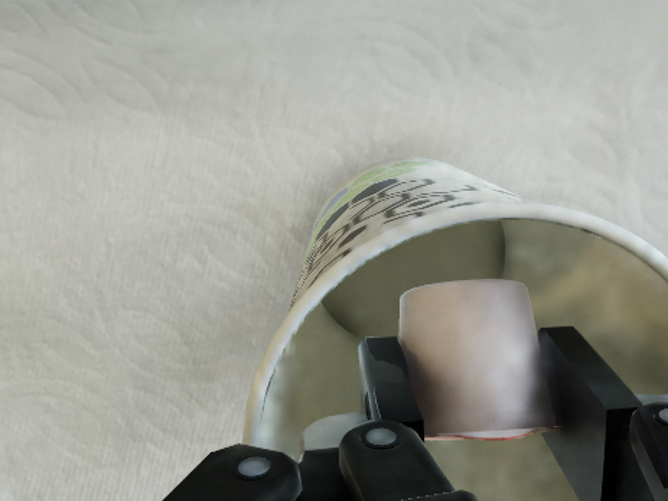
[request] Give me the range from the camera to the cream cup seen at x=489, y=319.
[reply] 155 mm.
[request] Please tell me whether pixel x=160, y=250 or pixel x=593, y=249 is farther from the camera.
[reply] Pixel x=160, y=250.
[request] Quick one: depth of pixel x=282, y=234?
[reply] 257 mm.
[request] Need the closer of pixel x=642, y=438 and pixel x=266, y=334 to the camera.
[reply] Pixel x=642, y=438.
